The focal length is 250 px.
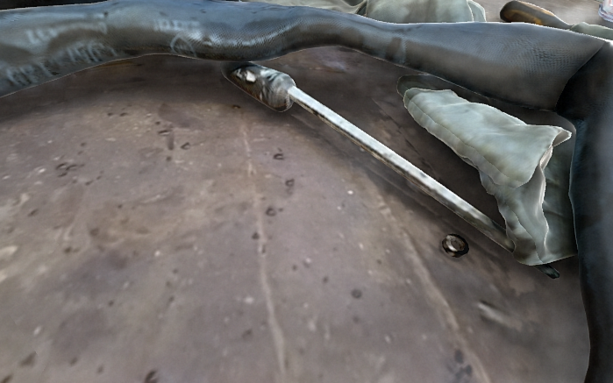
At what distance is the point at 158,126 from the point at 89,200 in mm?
55

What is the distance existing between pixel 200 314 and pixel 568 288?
0.505ft

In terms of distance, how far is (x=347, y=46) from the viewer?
0.141 m

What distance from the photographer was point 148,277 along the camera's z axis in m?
0.095

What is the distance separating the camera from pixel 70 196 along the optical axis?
11.2 centimetres

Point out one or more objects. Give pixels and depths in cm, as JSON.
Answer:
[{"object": "small metal nut", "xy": [457, 254], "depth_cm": 11.2}, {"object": "black rubber inner tube", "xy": [43, 53], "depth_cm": 12.4}]

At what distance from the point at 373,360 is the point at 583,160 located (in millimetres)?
121

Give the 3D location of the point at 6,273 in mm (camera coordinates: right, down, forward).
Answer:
(-110, 30, 90)

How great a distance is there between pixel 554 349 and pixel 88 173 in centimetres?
21.2

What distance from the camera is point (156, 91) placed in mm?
164

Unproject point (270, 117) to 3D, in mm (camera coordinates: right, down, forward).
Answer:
(-23, -48, 160)

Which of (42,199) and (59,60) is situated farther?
(59,60)

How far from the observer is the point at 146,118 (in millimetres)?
148

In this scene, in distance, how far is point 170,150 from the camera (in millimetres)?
135

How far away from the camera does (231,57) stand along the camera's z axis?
146mm

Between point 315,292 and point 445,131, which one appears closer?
point 315,292

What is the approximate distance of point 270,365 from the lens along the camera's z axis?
0.083 metres

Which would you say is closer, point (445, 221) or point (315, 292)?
point (315, 292)
